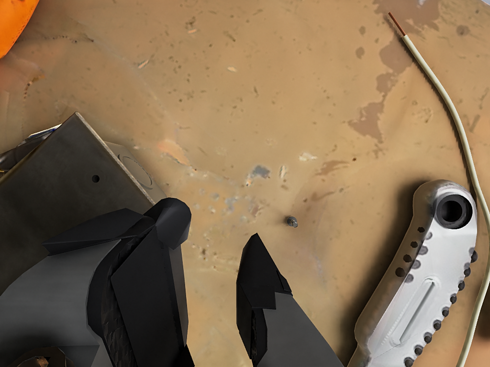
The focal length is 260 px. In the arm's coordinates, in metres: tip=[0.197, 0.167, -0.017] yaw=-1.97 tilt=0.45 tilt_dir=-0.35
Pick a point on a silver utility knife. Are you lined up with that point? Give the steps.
Silver utility knife: pixel (415, 300)
Going straight down, the gripper lands at: (233, 218)
Gap right in the image ~ 0.112 m
Gap up in the image ~ -0.048 m
Image right, in the arm's axes = (cos(yaw), sin(yaw)) = (cos(-1.97), sin(-1.97)) = (-0.389, -0.921)
Image up, in the arm's axes = (-sin(yaw), cos(yaw)) = (0.921, -0.389)
Move = gap right * image right + gap up * image up = 0.112 * (-0.389, -0.921) + (-0.048) * (0.921, -0.389) = (-0.088, -0.084) m
New position = tip + move = (0.197, 0.167) + (-0.088, -0.084) = (0.109, 0.083) m
Distance to move = sqrt((-0.088)**2 + (-0.084)**2) = 0.122 m
Lined up (within 0.02 m)? 0.122 >= 0.02, so no
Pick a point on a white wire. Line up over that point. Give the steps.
White wire: pixel (406, 41)
Going straight down, the gripper lands at: (233, 218)
Gap right in the image ~ 0.113 m
Gap up in the image ~ 0.116 m
Image right, in the arm's axes = (cos(yaw), sin(yaw)) = (cos(-1.97), sin(-1.97)) = (-0.389, -0.921)
Image up, in the arm's axes = (-sin(yaw), cos(yaw)) = (0.921, -0.389)
Move = gap right * image right + gap up * image up = 0.113 * (-0.389, -0.921) + 0.116 * (0.921, -0.389) = (0.063, -0.149) m
New position = tip + move = (0.197, 0.167) + (0.063, -0.149) = (0.260, 0.018) m
Distance to move = sqrt(0.063**2 + (-0.149)**2) = 0.162 m
Lined up before the move (within 0.02 m)? 0.162 >= 0.02, so no
